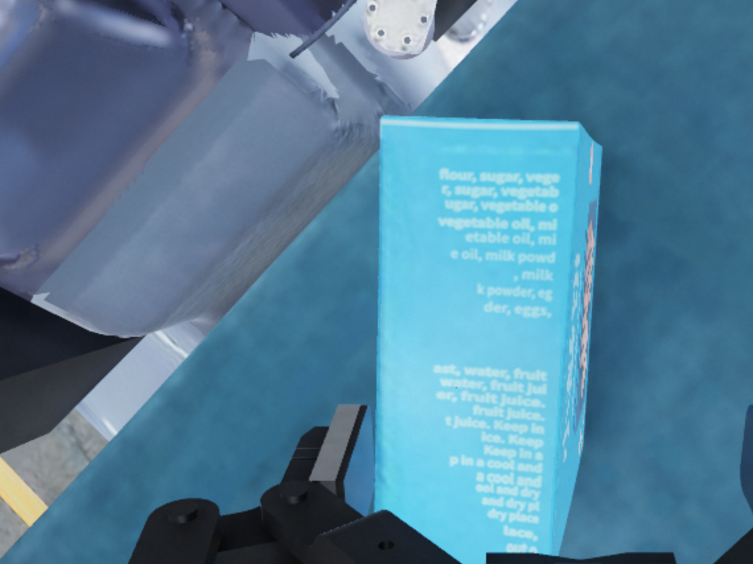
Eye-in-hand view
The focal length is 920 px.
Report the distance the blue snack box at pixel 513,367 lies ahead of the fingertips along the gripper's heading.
5.0 cm

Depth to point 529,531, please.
27.3 cm

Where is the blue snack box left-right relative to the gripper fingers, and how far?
Left by 1.0 cm

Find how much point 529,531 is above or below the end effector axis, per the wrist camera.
Down by 5.3 cm

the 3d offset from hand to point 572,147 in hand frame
Right by 0.6 cm, then up by 5.6 cm, then forward by 5.9 cm

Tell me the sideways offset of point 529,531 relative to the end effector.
Left by 0.5 cm

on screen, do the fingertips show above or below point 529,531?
Above

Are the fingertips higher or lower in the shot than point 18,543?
Higher

